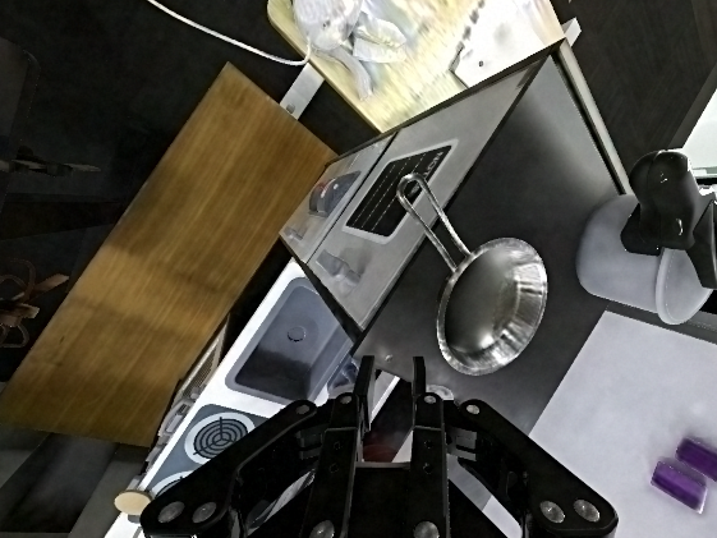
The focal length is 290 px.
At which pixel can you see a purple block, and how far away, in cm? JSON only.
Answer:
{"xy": [692, 451], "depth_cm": 31.2}

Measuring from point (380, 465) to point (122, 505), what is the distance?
717mm

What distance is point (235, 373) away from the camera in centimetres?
57.5

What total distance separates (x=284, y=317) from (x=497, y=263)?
0.507m

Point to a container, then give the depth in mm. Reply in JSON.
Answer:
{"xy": [619, 256], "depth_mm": 238}

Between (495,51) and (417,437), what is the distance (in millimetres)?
1014

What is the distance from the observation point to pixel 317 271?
420 millimetres

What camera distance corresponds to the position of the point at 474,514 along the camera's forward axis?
7.2cm

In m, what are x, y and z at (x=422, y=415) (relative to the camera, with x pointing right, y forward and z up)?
(0.027, 0.109, -0.061)

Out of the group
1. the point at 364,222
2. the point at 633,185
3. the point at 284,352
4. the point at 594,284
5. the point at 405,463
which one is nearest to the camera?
the point at 405,463

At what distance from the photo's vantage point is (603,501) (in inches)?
2.60

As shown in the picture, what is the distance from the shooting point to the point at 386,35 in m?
0.672

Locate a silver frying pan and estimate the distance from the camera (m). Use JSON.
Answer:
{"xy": [472, 298], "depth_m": 0.250}

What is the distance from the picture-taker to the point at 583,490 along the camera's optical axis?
70 mm

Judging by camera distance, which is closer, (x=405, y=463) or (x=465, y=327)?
(x=405, y=463)

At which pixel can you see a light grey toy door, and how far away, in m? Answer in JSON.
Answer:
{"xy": [363, 251], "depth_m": 0.323}

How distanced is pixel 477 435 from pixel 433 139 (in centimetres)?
32.6

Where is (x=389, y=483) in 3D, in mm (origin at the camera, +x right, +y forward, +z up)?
(11, 85, -69)

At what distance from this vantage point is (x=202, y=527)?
7.9cm

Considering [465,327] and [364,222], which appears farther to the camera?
[364,222]

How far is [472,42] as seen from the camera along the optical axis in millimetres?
752
